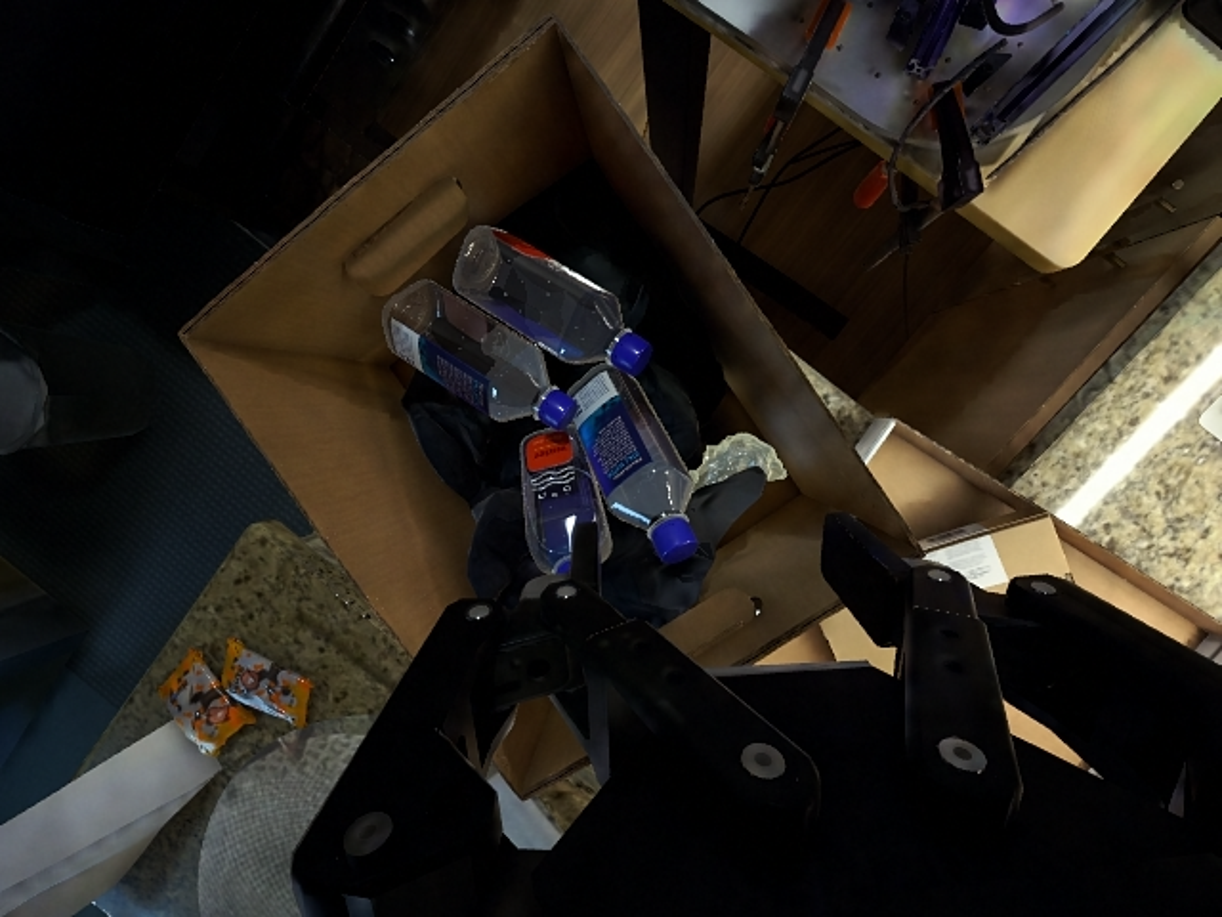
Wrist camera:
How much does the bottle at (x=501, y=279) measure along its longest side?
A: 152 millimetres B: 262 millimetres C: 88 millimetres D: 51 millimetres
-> A
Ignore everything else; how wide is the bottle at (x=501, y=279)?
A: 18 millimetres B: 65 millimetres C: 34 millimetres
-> B
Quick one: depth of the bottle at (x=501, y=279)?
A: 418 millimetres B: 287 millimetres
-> A
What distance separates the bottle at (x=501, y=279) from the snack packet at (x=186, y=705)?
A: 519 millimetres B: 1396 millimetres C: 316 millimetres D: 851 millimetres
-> A
